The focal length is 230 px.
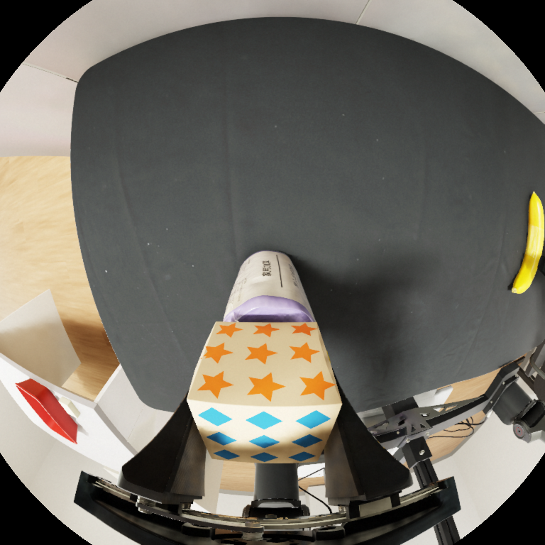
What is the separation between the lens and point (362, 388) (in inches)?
12.29

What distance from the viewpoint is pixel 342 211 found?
0.219 m

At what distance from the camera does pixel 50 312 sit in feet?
3.528

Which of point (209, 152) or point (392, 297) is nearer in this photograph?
point (209, 152)

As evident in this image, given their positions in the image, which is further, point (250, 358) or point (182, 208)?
point (182, 208)

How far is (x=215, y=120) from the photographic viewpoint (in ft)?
0.611

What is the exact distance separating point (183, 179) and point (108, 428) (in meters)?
0.709

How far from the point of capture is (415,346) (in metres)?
0.284

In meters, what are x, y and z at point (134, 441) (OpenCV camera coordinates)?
(-0.482, 0.592, 0.524)

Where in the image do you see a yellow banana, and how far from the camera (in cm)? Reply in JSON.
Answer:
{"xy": [519, 285], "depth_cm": 22.2}

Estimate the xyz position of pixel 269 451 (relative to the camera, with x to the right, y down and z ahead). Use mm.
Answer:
(-1, 82, 81)

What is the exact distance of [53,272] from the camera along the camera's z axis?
104.8 cm

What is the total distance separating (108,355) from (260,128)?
177.1 centimetres

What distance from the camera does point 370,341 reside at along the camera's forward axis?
0.910 ft

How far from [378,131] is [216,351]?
247 millimetres

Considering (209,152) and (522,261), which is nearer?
(209,152)

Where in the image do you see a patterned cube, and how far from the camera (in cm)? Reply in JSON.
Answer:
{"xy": [240, 366], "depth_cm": 8.6}

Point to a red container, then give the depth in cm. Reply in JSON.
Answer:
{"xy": [60, 412], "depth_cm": 39.9}

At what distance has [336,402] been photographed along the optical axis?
68 millimetres

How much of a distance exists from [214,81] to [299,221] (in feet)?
0.590
